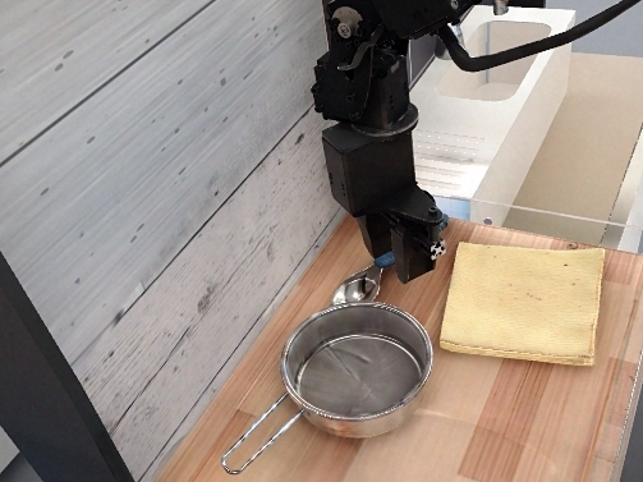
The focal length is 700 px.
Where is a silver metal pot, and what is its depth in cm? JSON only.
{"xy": [347, 395], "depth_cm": 45.6}
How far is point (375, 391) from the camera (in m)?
0.45
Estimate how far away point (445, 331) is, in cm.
46.9
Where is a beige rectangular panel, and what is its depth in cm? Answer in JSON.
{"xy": [629, 198], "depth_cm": 66.6}
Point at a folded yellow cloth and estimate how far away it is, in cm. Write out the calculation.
Location: (491, 280)
Edges: (448, 295), (599, 307)
Span in pixels = √((599 - 448)² + (307 - 295)²) = 151 px
Physical span ≈ 9.9 cm
Depth = focal length · physical span / span in pixels = 700 · 9.9 / 151 = 45.9 cm
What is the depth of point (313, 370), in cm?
47.5
